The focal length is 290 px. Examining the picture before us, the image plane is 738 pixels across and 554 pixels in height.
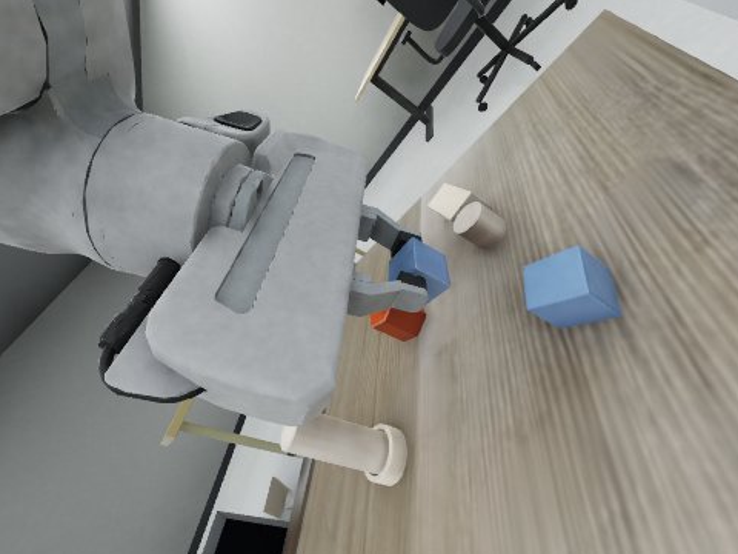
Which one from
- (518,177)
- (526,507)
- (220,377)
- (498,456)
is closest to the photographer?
(220,377)

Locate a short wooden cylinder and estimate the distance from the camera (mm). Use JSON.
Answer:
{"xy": [471, 223], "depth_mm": 229}

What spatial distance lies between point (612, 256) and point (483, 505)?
0.491 ft

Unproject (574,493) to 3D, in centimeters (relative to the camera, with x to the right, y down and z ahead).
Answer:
(8.7, 9.3, 12.9)

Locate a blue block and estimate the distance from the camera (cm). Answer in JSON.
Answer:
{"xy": [435, 263], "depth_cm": 18.1}

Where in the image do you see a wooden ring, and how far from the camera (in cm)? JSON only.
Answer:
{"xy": [394, 457], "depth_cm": 21.1}

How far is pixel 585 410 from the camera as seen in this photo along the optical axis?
14.0cm

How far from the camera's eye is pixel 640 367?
5.14 inches

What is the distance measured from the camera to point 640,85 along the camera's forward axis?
194mm

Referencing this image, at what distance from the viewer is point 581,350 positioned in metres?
0.15

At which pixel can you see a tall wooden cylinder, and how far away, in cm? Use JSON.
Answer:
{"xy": [348, 443], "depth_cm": 20.2}

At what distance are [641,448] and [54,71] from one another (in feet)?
0.88

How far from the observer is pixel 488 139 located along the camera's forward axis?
32.4 cm

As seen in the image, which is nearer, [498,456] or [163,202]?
[163,202]

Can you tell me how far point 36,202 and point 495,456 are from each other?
0.846 feet

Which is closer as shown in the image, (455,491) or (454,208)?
(455,491)

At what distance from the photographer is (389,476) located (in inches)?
8.25

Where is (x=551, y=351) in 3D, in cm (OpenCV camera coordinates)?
(9.8, 4.1, 16.4)

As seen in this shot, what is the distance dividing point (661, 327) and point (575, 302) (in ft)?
0.10

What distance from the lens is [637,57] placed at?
0.676 feet

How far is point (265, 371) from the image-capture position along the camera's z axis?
9.8 cm
